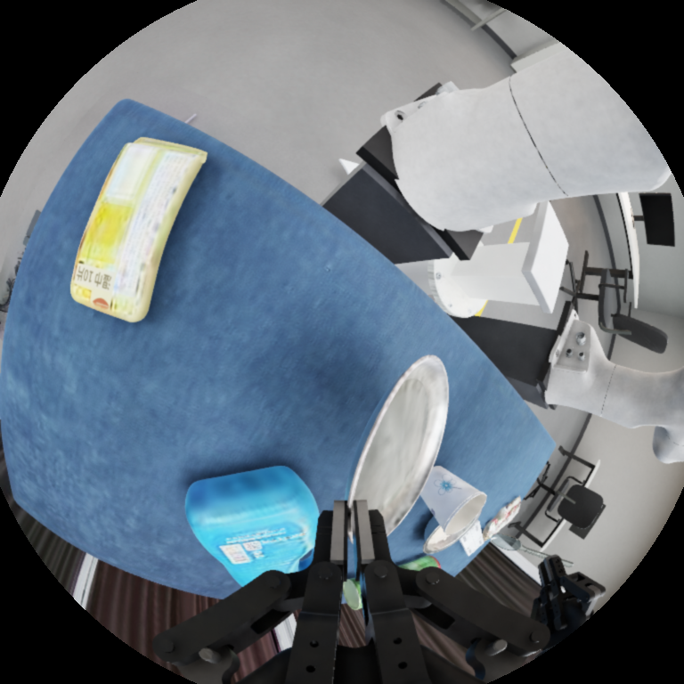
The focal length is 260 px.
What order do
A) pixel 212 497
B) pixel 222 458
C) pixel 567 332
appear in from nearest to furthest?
pixel 212 497 < pixel 222 458 < pixel 567 332

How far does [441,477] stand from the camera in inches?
11.70

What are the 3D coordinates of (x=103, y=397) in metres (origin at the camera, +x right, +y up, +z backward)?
(-0.221, -0.052, -0.160)

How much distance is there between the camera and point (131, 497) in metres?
0.18

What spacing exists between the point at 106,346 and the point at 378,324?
258 millimetres

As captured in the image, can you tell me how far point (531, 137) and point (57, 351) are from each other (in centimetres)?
41.7

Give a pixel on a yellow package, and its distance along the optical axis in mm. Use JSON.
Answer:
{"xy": [135, 179], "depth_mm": 124}

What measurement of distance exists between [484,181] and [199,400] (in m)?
0.30

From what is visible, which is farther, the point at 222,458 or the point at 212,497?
the point at 222,458

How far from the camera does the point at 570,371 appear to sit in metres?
0.36

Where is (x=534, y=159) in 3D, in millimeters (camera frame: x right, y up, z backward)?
(128, 121, -105)

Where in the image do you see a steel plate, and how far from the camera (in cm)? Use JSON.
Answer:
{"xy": [403, 444], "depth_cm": 17.0}

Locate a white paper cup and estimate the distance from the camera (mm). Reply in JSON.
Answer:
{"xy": [440, 492], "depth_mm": 276}

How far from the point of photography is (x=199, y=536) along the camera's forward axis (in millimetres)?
153

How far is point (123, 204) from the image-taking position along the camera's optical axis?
125mm

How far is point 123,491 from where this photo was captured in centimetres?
17.5

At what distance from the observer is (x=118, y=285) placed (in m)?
0.14

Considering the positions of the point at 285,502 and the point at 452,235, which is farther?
the point at 452,235

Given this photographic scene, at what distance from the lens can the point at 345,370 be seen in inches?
9.55

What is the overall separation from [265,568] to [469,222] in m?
0.42
